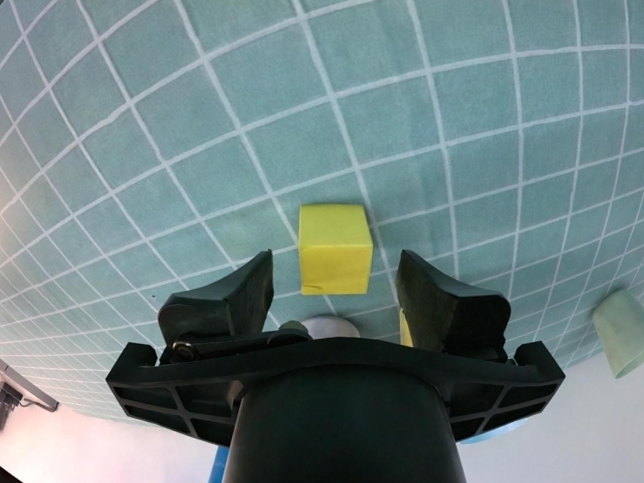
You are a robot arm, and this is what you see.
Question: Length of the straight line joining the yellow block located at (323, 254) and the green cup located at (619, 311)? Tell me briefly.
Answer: Looks like 324 millimetres.

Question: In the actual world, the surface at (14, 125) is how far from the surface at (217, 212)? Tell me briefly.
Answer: Looks like 159 millimetres.

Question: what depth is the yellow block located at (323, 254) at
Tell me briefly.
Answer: Depth: 145 millimetres.

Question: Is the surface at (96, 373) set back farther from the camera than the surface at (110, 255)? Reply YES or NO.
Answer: YES.

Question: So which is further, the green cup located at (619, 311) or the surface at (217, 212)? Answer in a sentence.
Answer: The green cup located at (619, 311) is the farther one.

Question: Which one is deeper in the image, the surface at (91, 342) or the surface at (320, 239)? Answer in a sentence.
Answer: I think the surface at (91, 342).

